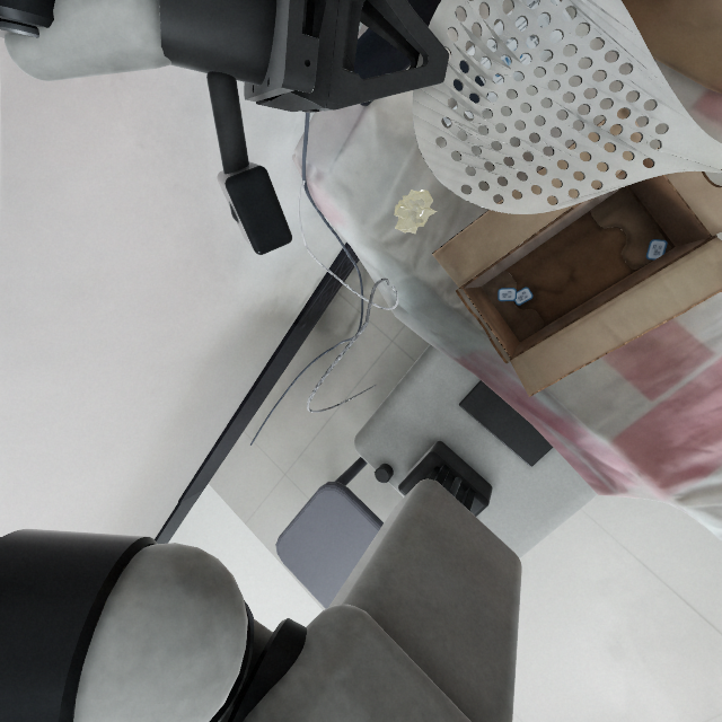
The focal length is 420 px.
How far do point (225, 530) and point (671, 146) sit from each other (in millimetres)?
1669

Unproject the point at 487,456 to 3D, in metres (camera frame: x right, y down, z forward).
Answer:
(0.281, 0.211, 0.926)

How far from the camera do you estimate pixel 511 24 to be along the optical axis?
9.47 inches

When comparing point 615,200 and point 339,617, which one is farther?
point 615,200

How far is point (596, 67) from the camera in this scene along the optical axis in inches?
9.76

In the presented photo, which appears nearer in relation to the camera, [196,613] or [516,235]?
[196,613]

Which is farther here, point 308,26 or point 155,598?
point 308,26

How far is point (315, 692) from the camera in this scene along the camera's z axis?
0.24 m

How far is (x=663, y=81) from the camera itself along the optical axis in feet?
0.80

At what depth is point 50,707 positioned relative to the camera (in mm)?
147

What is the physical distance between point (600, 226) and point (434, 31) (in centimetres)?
39.0

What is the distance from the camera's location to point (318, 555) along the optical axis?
3.405ft

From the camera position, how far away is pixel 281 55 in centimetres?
17.3

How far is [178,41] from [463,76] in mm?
159

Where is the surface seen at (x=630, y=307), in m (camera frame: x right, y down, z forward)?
(0.258, -0.051, 0.402)

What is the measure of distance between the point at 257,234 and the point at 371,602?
30.1 cm

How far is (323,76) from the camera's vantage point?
0.20 meters
